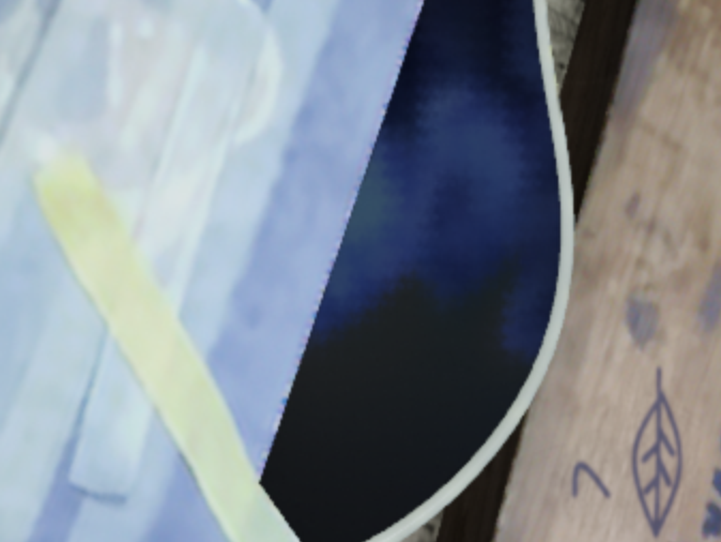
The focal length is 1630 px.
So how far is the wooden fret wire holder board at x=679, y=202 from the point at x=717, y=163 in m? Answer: 0.015 metres
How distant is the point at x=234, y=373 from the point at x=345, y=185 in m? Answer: 0.034 metres
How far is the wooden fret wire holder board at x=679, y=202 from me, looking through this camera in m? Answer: 0.370 metres
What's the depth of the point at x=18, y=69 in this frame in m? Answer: 0.228 metres
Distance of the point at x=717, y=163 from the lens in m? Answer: 0.376 metres
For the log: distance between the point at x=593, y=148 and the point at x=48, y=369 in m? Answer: 0.170 metres
